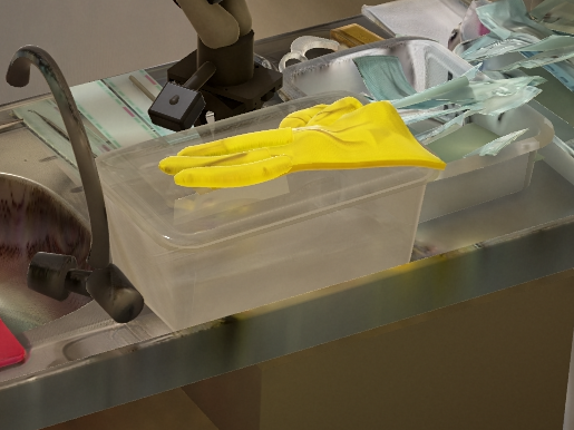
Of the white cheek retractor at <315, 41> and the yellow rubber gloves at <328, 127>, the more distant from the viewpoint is the white cheek retractor.
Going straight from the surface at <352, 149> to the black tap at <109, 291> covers twenty-eight centimetres.
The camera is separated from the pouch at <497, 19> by three hundred three centimetres.
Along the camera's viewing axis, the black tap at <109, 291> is two hundred fifty-two centimetres out.
